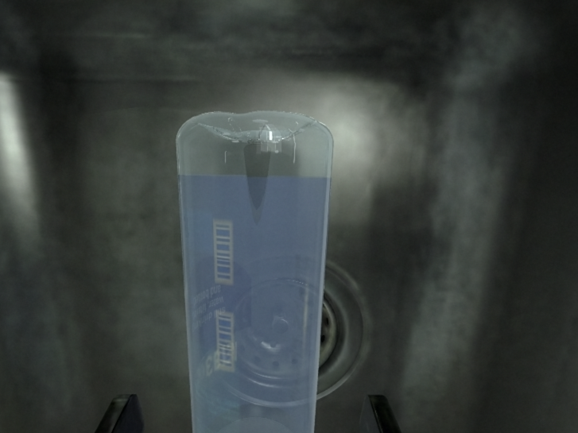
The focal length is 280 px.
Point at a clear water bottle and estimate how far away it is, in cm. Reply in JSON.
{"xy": [248, 296], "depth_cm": 11.1}
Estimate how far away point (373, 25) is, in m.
0.142
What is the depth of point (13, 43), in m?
0.144
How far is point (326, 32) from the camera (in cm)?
14.4
